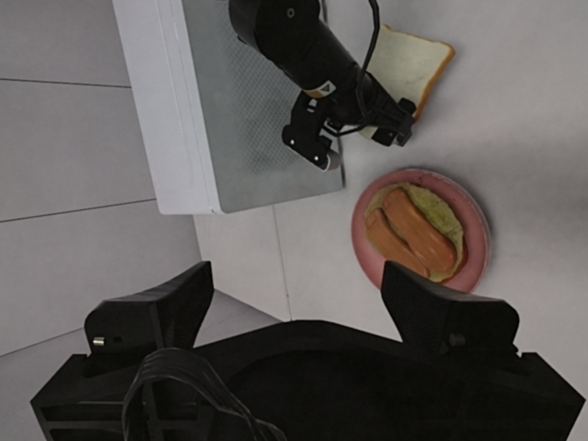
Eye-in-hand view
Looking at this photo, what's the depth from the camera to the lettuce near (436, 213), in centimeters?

~39.9 centimeters

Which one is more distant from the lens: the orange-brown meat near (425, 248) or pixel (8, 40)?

pixel (8, 40)

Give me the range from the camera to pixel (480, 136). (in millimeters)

~368 millimeters

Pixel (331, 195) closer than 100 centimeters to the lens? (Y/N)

Y

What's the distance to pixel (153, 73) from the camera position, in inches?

~18.7 inches

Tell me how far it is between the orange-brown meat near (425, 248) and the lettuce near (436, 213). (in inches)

~2.0 inches

